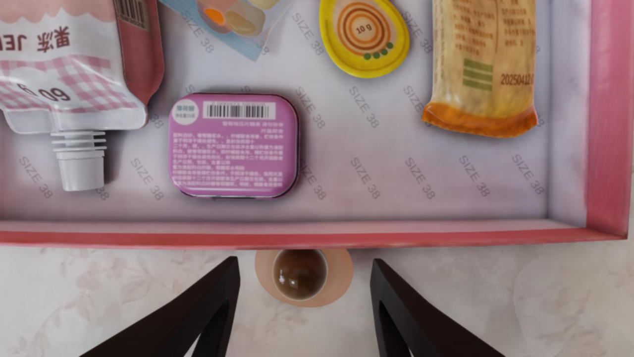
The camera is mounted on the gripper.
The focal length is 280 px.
Quick check: how far is the spot at pixel (542, 356) from the orange edged biscuit packet at (470, 102)? Answer in metres. Format: JSON
=> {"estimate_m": 0.134}
In the actual world, the purple mint tin at (218, 159) is how far from the yellow egg shaped snack at (371, 36)? Answer in metres. Format: JSON
=> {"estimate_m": 0.088}
How far away from the viewer does the spot at pixel (471, 194) sit? Answer in metres. Format: JSON
=> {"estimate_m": 0.139}
Judging from the image, how far is the spot at pixel (225, 147) from the spot at pixel (615, 57)? Answer in metres. Format: JSON
=> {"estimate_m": 0.165}
Estimate depth: the purple mint tin at (218, 159). Answer in metres. Format: JSON
=> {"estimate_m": 0.123}
What's the depth to the orange edged biscuit packet at (470, 102)? Answer in metres. Format: JSON
=> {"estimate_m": 0.117}
depth from camera for the spot at pixel (542, 356)
Answer in metres. Format: JSON
=> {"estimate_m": 0.140}
